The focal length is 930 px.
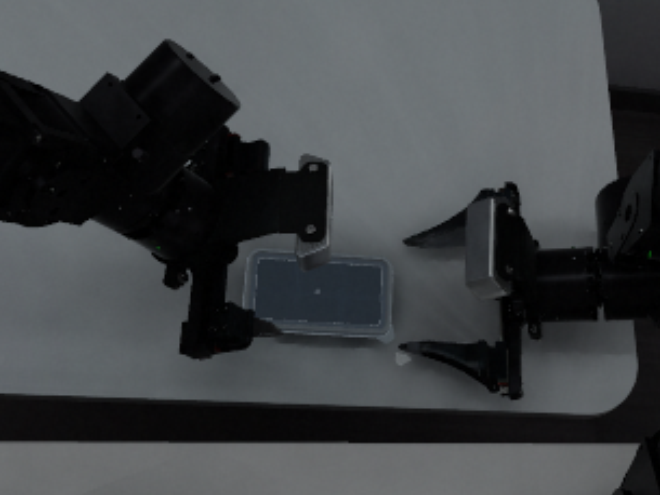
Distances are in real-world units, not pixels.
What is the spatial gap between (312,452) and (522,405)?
20.0 centimetres

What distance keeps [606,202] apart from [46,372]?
0.456 m

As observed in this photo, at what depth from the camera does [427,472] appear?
0.627 m

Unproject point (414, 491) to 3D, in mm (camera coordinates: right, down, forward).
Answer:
(57, 165, 621)

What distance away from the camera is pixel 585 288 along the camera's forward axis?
0.673m

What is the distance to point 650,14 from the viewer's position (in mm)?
1380

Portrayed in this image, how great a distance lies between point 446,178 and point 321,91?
14.0 centimetres

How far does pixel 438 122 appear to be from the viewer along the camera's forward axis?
84.1 centimetres

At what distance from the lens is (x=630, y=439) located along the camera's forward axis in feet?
4.507

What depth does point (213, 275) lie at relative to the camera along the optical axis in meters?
0.632

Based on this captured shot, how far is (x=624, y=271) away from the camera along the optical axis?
66.7 cm

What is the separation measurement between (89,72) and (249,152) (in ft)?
0.774

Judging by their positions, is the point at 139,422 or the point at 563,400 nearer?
the point at 563,400

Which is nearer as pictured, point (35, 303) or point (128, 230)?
point (128, 230)

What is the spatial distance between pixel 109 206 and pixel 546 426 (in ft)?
3.221

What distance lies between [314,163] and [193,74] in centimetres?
10.9

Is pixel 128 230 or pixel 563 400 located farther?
pixel 563 400

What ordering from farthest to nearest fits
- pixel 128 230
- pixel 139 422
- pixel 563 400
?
pixel 139 422, pixel 563 400, pixel 128 230

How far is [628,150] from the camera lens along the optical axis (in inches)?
62.07

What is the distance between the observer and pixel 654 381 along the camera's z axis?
1.412 m

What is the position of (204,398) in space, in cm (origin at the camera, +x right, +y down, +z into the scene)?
(-9.6, 11.7, 73.0)

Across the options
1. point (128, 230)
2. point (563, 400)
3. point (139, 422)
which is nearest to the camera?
point (128, 230)

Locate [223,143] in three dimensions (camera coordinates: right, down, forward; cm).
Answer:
(-7.5, -7.4, 67.6)
